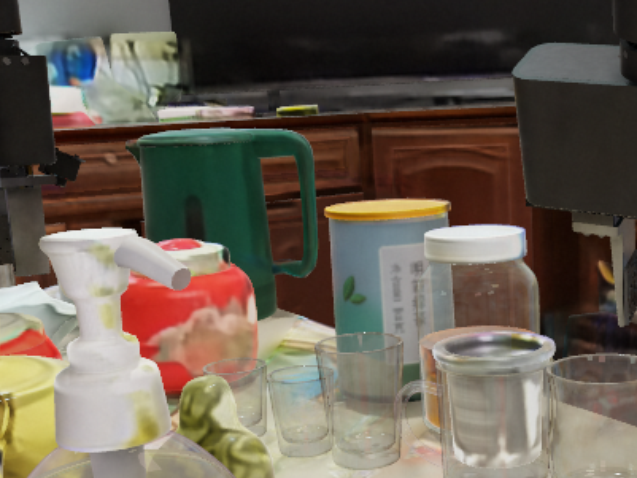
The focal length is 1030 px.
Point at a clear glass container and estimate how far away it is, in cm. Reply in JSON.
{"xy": [610, 447], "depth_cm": 59.1}
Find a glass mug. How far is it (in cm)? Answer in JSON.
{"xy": [505, 466], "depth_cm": 62.1}
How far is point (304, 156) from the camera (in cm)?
118.2
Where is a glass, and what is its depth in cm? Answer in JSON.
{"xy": [351, 396], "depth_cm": 67.9}
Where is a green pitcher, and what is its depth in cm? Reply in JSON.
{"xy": [189, 165], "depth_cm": 112.6}
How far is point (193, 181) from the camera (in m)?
1.129
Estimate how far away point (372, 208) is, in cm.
84.3
